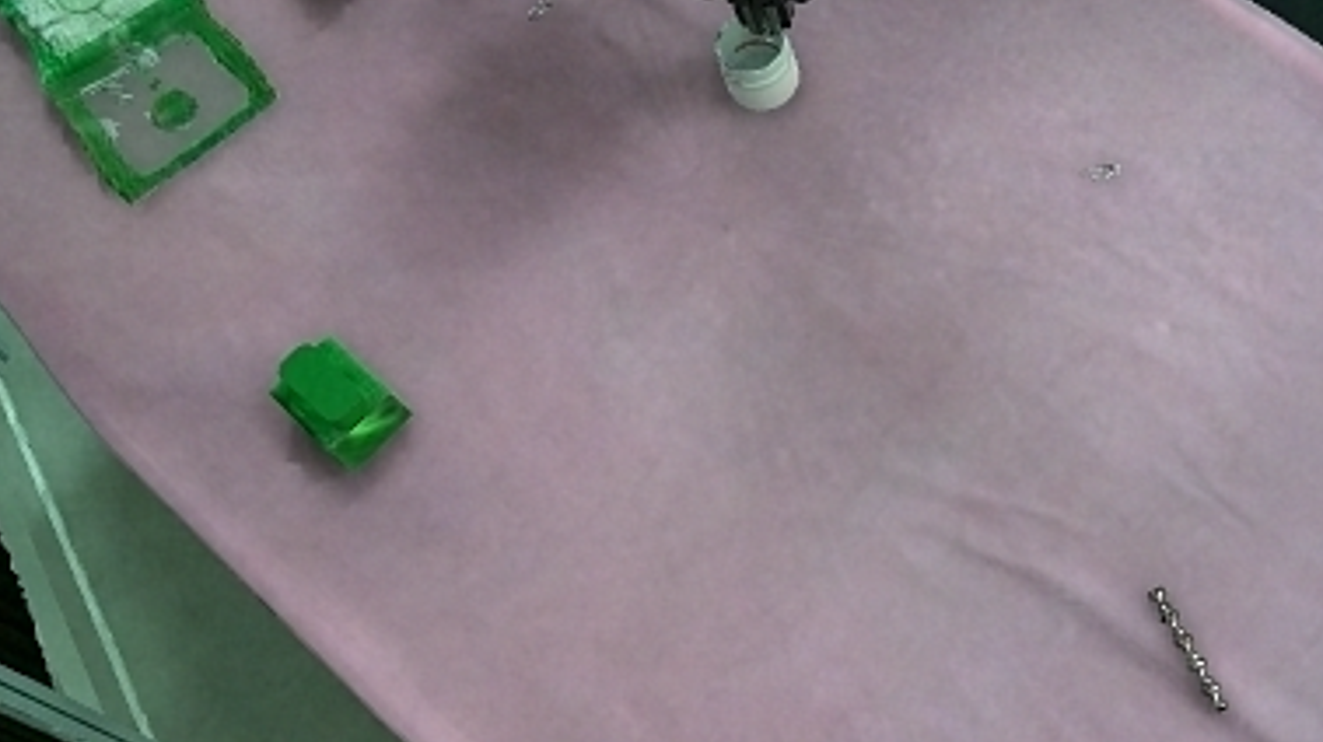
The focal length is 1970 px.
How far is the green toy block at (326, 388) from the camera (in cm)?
122.7
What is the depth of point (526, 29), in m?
1.369
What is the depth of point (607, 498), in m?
1.229
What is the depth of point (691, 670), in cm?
118.0
